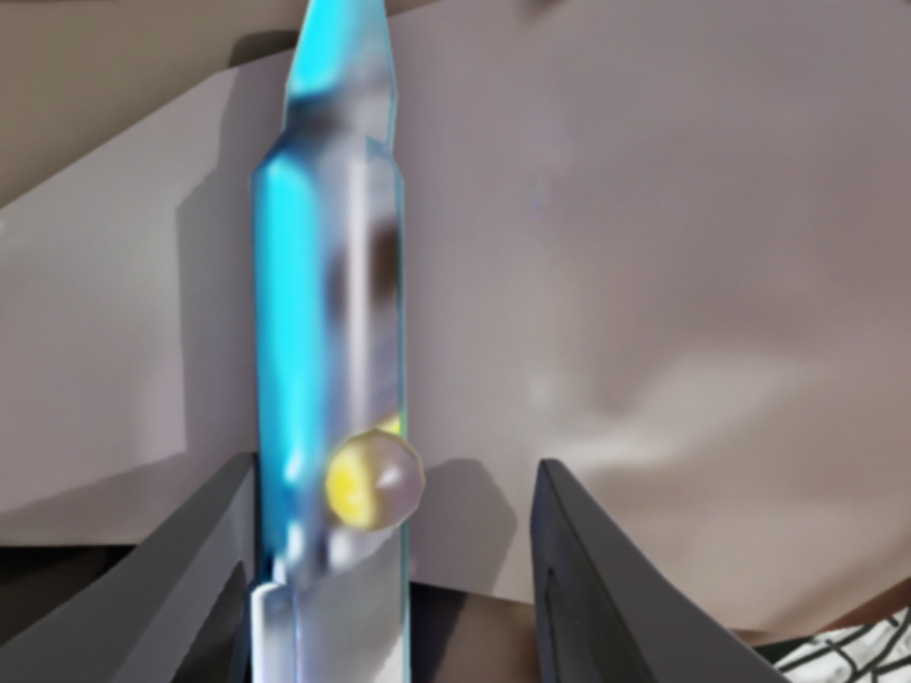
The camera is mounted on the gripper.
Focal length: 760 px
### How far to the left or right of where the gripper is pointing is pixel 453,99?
Best guess: 0.3 inches to the right.

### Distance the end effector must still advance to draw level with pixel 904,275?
That'd be 1.0 inches.

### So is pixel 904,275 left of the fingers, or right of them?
Right.

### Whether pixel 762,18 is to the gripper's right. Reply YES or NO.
YES

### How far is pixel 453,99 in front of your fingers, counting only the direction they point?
1.6 inches in the pointing direction.

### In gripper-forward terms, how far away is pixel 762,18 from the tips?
1.9 inches.

